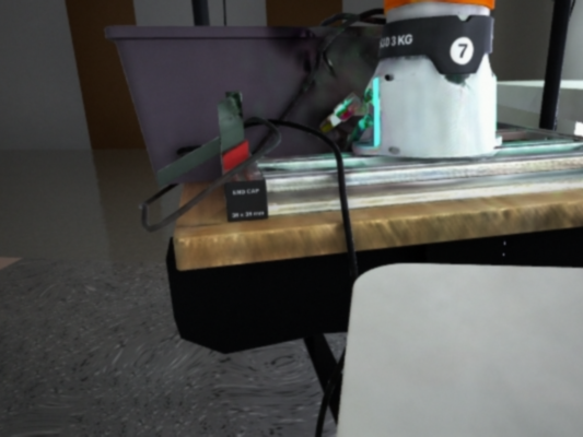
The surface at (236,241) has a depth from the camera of 0.390 m.
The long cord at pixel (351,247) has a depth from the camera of 0.391 m.
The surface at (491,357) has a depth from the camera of 0.217 m.
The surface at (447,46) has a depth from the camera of 0.434 m.
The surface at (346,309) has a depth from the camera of 0.485 m.
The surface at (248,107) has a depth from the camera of 0.557 m.
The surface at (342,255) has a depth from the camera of 0.463 m.
